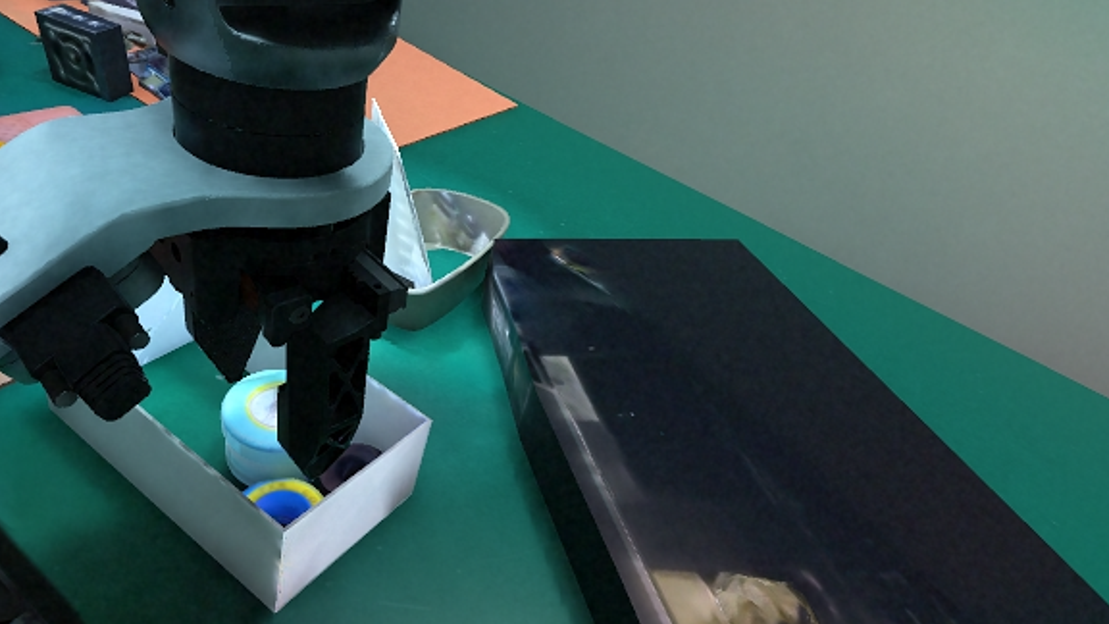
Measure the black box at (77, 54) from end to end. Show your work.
Physical span ~ 6.8 cm
Opposite edges: (48, 62), (124, 43)
Apparent span = sqrt((124 - 48)**2 + (62 - 43)**2) = 78 px
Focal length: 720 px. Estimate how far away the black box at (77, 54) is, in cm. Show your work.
Distance from the camera = focal length * physical span / apparent span = 720 * 6.8 / 78 = 62.8 cm
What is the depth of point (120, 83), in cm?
60.2
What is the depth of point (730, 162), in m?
2.011
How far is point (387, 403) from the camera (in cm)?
34.6
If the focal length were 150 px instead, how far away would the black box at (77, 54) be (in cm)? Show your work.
Distance from the camera = focal length * physical span / apparent span = 150 * 6.8 / 78 = 13.1 cm
